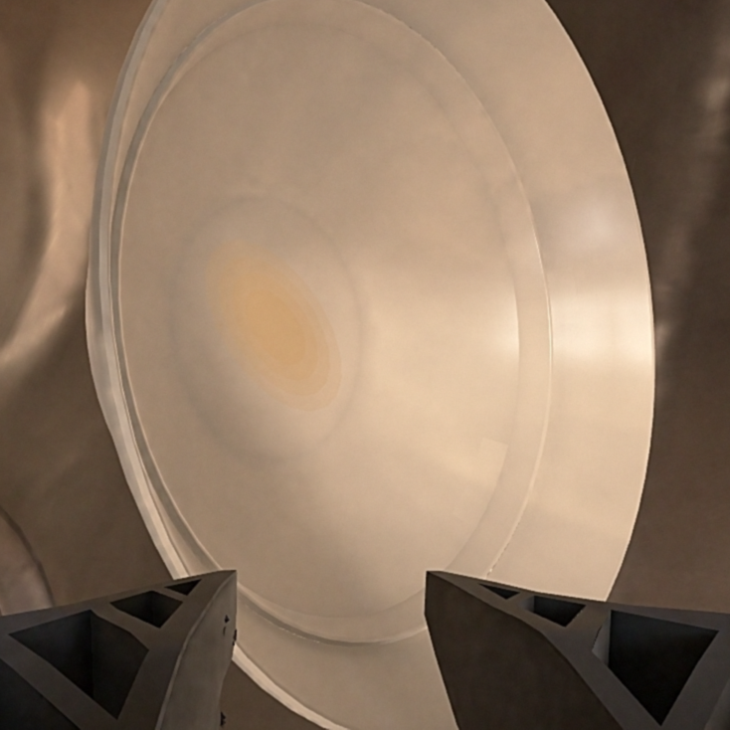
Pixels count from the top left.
The approach depth from the fingertips to the white dish at (532, 440) is about 18.8 centimetres.
The approach depth from the fingertips to the surface at (698, 503) is about 28.5 centimetres.
To line up with the white dish at (532, 440), the gripper must shift right.
